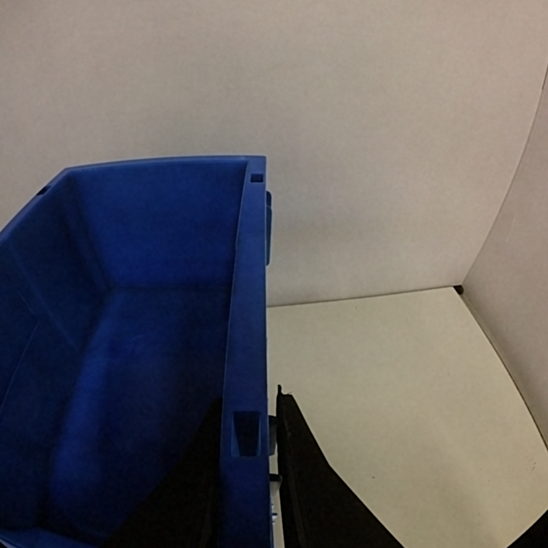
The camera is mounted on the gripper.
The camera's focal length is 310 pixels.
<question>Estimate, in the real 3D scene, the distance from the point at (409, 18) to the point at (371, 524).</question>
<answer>About 17.2 inches</answer>
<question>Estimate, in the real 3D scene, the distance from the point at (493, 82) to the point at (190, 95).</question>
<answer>About 16.7 inches</answer>
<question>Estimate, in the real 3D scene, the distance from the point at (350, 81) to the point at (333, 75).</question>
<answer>About 0.9 inches</answer>
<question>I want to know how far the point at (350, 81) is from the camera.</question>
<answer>About 12.3 inches</answer>
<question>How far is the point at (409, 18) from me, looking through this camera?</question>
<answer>About 10.1 inches</answer>
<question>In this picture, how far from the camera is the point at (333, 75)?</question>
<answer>About 12.0 inches</answer>
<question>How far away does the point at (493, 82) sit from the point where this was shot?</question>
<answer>About 12.4 inches</answer>
